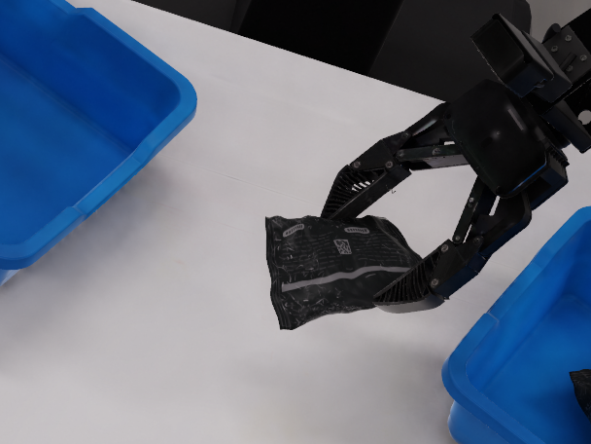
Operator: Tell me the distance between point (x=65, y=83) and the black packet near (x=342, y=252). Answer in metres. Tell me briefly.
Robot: Looks like 0.28 m.
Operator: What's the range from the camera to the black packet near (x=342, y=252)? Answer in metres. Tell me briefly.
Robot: Maybe 1.55 m.
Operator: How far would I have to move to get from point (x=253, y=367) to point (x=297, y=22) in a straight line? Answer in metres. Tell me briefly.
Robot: About 0.82 m apart.
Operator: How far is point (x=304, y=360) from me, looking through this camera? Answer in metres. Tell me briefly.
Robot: About 1.62 m from the camera.
